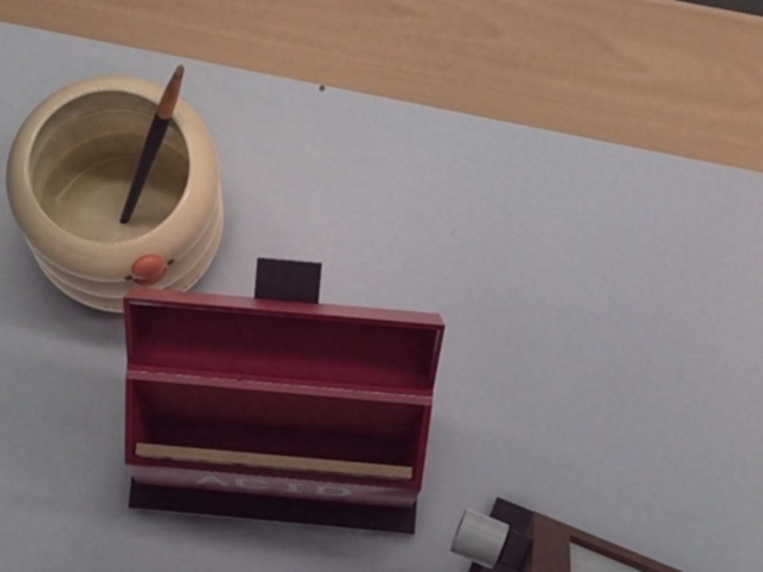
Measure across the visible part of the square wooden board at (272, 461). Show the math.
True size ≈ 12.6 cm
Opposite edges: (136, 449), (411, 474)
Size in the image = √((411 - 136)² + (474 - 449)²) = 276 px
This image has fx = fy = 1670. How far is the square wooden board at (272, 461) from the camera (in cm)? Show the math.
Distance = focal length × true size / size in the image = 1670 × 12.6 / 276 = 76.2 cm
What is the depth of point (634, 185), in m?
0.905
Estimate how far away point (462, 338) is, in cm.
88.5
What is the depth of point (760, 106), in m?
0.938
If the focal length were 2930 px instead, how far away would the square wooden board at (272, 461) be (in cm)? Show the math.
Distance = focal length × true size / size in the image = 2930 × 12.6 / 276 = 133.8 cm
